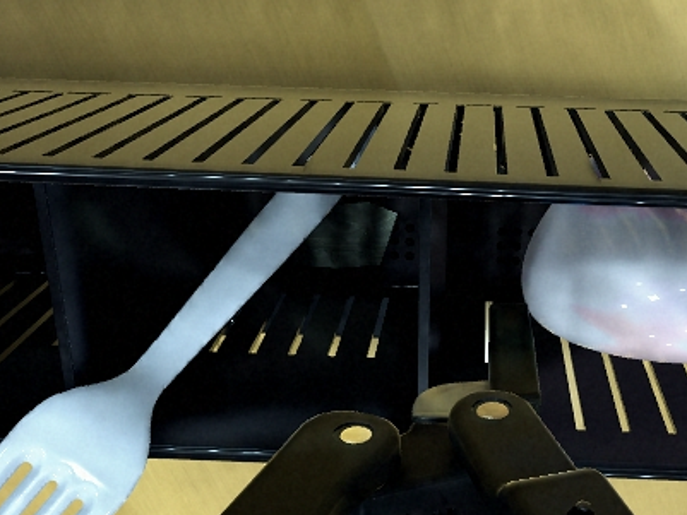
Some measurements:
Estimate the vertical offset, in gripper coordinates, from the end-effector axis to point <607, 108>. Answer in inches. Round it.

1 inch up.

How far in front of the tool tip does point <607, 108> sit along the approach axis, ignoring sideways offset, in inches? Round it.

~4 inches.

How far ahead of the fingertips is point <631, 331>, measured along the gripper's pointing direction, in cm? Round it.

~2 centimeters.

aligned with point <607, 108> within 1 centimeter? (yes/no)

No.

